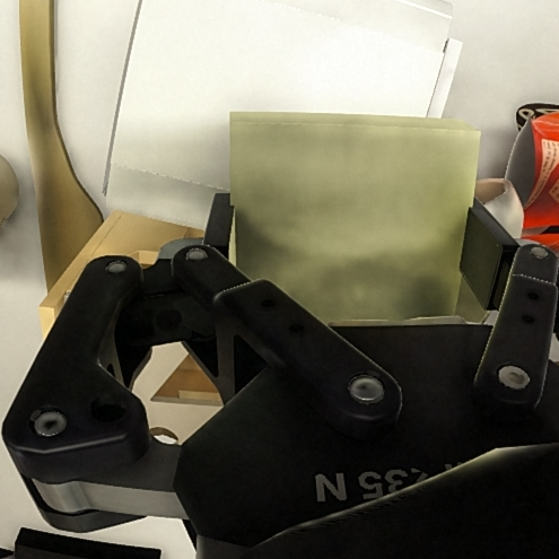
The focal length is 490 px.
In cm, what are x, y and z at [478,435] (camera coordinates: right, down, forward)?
(3.2, 2.6, 7.3)

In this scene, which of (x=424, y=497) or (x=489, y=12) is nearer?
(x=424, y=497)

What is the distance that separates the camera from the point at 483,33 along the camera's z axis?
0.934 ft

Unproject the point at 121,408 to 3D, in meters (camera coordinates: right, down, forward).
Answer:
(-0.025, 0.022, 0.077)

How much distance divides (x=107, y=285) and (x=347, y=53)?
119 mm

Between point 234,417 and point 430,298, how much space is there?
0.103 m

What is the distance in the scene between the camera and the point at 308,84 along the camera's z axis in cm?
16.8

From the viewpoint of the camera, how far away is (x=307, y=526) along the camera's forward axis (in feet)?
0.154

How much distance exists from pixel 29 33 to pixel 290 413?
30.3cm

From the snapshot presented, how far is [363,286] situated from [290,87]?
75mm

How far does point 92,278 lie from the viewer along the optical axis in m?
0.104

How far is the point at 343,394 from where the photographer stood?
0.074 metres

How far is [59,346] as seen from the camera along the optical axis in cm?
8.5

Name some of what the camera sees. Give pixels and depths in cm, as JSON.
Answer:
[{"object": "wooden spatula", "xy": [63, 197], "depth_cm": 31.8}]

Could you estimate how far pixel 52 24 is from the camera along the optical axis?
0.265m

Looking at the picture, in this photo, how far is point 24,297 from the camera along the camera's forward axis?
1.184ft

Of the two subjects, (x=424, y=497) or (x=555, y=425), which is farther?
(x=555, y=425)

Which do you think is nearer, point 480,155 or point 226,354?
point 226,354
